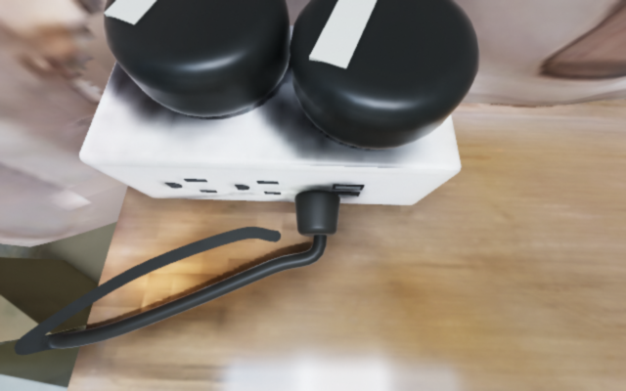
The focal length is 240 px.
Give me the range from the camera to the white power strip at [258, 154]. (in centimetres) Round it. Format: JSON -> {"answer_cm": 8}
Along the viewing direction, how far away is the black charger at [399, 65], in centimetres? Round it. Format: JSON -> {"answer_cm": 7}
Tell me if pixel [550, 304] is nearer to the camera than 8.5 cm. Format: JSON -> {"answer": false}
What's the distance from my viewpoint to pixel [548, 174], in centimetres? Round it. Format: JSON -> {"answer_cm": 14}
